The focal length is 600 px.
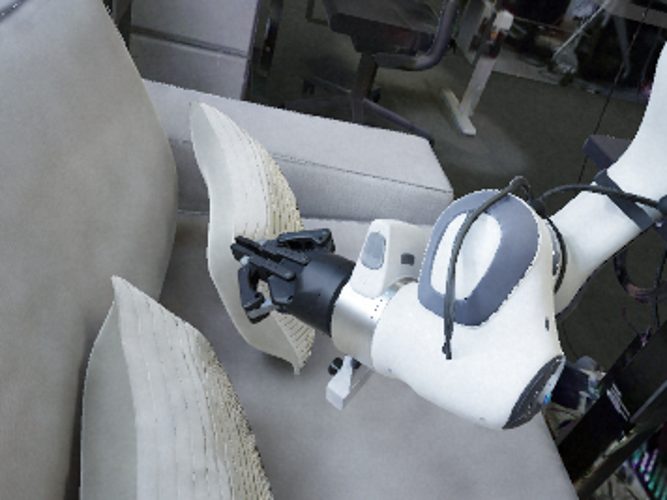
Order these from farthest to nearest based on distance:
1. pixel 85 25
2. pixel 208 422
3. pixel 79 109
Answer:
pixel 85 25 > pixel 79 109 > pixel 208 422

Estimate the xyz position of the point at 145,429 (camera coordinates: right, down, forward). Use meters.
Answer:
(-0.165, 0.158, 0.525)

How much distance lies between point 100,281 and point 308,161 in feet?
1.912

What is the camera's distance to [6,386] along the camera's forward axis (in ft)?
1.595

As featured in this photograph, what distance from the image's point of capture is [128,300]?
596 mm

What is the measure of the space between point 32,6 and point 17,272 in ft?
1.249

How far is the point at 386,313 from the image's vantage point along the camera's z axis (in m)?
0.488

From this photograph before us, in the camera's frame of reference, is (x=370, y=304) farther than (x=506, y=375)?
Yes

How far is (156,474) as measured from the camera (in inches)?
19.64

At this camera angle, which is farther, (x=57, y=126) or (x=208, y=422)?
(x=57, y=126)

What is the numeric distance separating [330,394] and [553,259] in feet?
0.816

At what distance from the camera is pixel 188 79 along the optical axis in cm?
201.0

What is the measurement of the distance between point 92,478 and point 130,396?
7.3 cm

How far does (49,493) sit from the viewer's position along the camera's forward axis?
0.528 meters

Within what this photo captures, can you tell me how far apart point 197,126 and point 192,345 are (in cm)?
46.8

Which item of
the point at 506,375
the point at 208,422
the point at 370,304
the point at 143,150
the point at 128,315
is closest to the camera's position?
the point at 506,375

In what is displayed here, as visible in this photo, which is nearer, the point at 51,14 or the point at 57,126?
the point at 57,126

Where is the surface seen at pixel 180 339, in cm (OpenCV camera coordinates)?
(-15.7, 9.2, 61.4)

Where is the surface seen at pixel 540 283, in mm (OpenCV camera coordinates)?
(155, 25, 445)

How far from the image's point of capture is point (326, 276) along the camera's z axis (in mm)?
540

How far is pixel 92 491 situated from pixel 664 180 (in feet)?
1.778

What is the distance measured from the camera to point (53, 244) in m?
0.606

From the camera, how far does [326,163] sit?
120.4 cm
